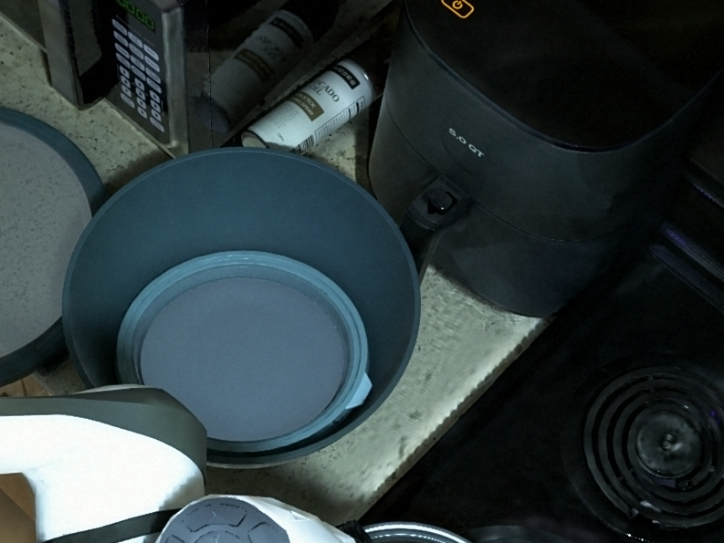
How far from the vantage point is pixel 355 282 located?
151.2 centimetres

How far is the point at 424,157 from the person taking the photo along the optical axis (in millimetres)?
1452

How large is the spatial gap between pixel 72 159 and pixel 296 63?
0.753ft

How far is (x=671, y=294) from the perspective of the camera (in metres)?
1.520

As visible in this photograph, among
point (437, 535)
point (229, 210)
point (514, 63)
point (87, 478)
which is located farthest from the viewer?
point (229, 210)

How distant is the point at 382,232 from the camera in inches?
57.86

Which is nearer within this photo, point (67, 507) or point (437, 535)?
point (67, 507)

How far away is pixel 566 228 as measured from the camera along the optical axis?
1406 mm

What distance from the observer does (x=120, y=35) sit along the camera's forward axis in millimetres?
1468

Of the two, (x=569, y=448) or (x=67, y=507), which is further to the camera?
(x=569, y=448)

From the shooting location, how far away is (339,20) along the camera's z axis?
5.339ft

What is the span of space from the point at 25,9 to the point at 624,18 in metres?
0.572

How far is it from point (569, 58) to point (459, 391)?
1.110 feet

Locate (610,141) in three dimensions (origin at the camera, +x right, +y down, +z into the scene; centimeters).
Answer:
(19.2, -10.0, 130.9)

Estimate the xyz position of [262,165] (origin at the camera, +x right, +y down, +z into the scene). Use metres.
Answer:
(-0.088, -0.093, 1.493)

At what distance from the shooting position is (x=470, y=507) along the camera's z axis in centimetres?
141.4

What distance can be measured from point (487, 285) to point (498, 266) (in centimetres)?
3.9

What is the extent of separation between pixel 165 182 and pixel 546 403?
15.09 inches

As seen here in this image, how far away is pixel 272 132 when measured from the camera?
5.182 ft

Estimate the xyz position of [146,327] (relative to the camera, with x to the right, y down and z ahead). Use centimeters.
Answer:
(-18.9, 4.9, 149.1)

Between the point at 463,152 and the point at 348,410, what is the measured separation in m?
0.238

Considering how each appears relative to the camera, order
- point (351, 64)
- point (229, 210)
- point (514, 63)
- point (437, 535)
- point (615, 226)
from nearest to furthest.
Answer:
point (437, 535)
point (514, 63)
point (615, 226)
point (229, 210)
point (351, 64)

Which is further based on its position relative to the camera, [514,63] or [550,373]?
[550,373]
